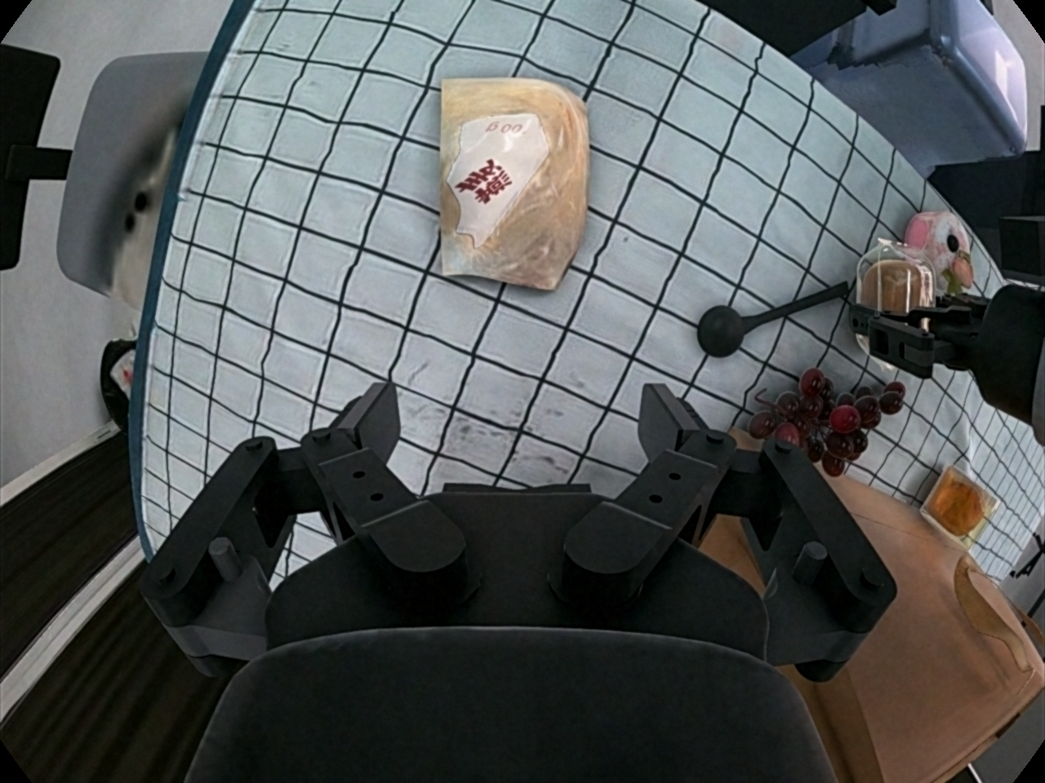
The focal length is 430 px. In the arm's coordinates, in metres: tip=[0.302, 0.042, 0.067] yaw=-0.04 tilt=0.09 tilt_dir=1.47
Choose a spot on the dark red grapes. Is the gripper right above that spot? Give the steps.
Dark red grapes: at (863, 408)
Going straight down, the gripper lands at: (519, 335)
Error right in the picture ≈ 0.250 m
Error up in the picture ≈ -0.037 m
Picture right, in the arm's axes = (cos(yaw), sin(yaw)) = (cos(-0.04), sin(-0.04)) = (0.999, -0.040)
Picture up, in the arm's axes = (-sin(yaw), cos(yaw)) = (0.040, 0.999)
Move = error right × picture right + error up × picture up = 0.250 × (0.999, -0.040) + (-0.037) × (0.040, 0.999) = (0.248, -0.047) m
Goal = tip + move = (0.302, 0.042) + (0.248, -0.047) = (0.550, -0.005) m
Distance to move = √(0.248² + (-0.047)²) = 0.252 m
Lined up (within 0.02 m)? 0.252 ≥ 0.02, so no
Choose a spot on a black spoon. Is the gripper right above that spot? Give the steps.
Black spoon: at (727, 333)
Going straight down, the gripper lands at: (519, 335)
Error right in the picture ≈ 0.136 m
Error up in the picture ≈ 0.006 m
Picture right, in the arm's axes = (cos(yaw), sin(yaw)) = (cos(-0.04), sin(-0.04)) = (0.999, -0.040)
Picture up, in the arm's axes = (-sin(yaw), cos(yaw)) = (0.040, 0.999)
Move = error right × picture right + error up × picture up = 0.136 × (0.999, -0.040) + 0.006 × (0.040, 0.999) = (0.136, 0.001) m
Goal = tip + move = (0.302, 0.042) + (0.136, 0.001) = (0.438, 0.043) m
Distance to move = √(0.136² + 0.001²) = 0.136 m
Lined up (within 0.02 m)? 0.136 ≥ 0.02, so no
